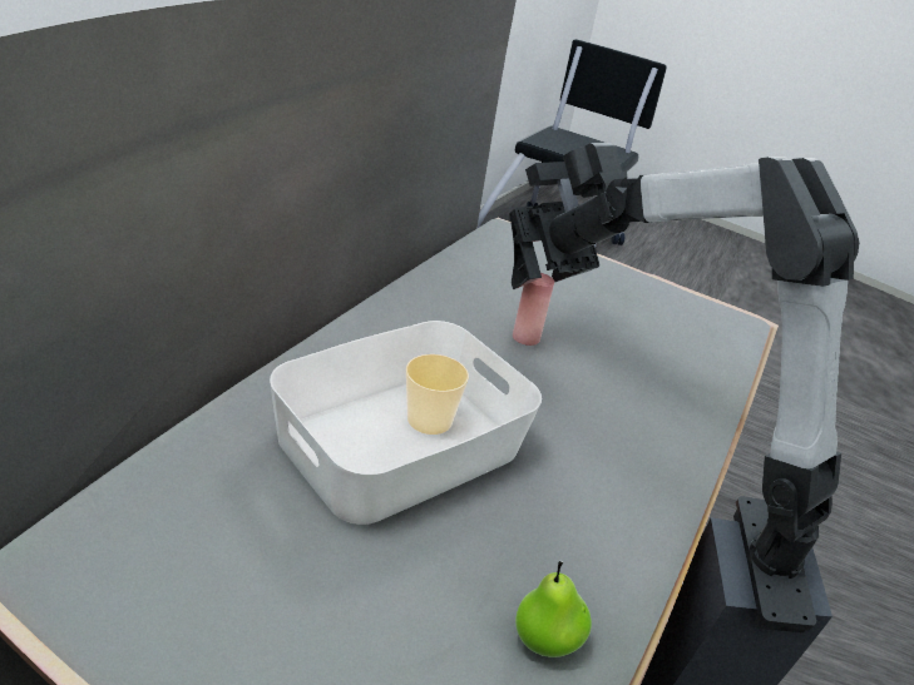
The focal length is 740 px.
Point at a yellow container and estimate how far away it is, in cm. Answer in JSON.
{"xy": [430, 397], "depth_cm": 86.4}
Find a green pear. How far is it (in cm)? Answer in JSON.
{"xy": [539, 618], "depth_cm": 64.0}
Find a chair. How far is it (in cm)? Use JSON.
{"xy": [494, 197], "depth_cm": 288.6}
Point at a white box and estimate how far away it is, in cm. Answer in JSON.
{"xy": [320, 392], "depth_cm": 89.0}
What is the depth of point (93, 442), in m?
0.755
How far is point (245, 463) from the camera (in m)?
0.809
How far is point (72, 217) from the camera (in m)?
0.625
